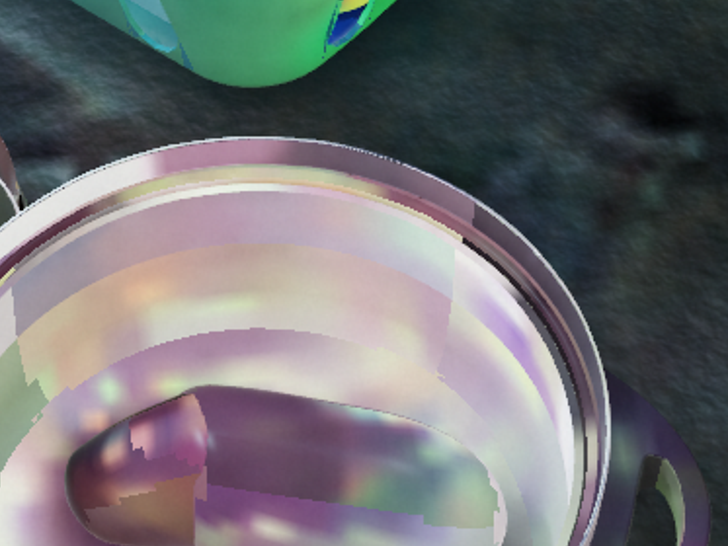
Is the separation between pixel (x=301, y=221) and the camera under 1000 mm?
yes
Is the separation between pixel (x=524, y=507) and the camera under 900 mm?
yes
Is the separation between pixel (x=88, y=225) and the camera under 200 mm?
no
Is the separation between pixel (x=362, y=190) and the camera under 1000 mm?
yes
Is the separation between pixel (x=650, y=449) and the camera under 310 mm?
no
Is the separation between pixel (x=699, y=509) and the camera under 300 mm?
no
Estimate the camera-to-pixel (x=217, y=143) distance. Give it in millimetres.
481 mm
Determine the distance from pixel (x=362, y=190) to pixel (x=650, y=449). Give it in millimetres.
71 mm
